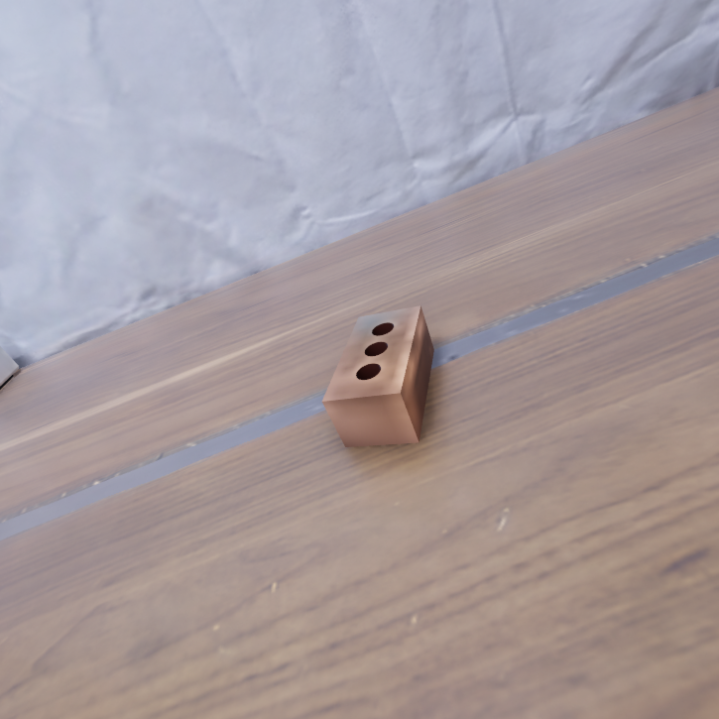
Input: Estimate the camera's range to the small red brick at column 377, row 380. Measure in mm. Answer in JSON.
Output: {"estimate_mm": 182}
Input: Estimate the camera's range to point column 261, row 585. Measure in mm. Answer in JSON.
Output: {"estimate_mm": 156}
Input: Estimate the camera's range to point column 378, row 674. Measure in mm. Answer in JSON.
Output: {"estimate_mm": 120}
Input: Estimate the camera's range to point column 5, row 343. Measure in mm. Answer in JSON.
Output: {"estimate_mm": 476}
Input: Estimate the camera's range to point column 641, row 261. Measure in mm. Answer in JSON.
Output: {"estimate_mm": 239}
Input: Estimate the camera's range to point column 138, row 441. Measure in mm. Answer in JSON.
Output: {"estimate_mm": 266}
Input: Report the depth value at point column 521, row 153. Measure in mm. Answer in JSON.
Output: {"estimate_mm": 456}
